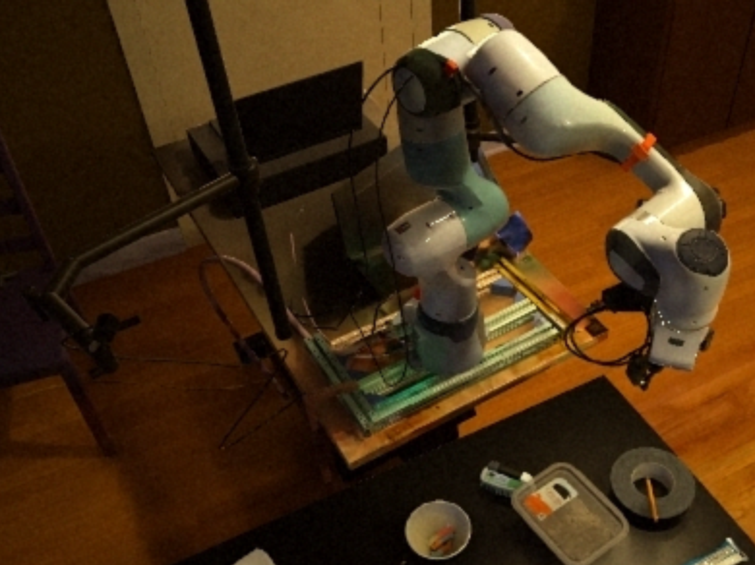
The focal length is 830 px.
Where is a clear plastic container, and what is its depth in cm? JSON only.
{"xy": [573, 525], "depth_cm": 145.6}
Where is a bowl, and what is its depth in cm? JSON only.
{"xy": [442, 515], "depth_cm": 150.7}
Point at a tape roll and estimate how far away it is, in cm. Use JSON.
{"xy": [628, 498], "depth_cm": 151.6}
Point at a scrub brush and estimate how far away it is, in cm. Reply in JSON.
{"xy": [512, 476], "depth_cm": 153.2}
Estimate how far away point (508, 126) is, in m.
1.171
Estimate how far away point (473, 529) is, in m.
1.525
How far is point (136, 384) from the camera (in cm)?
273.7
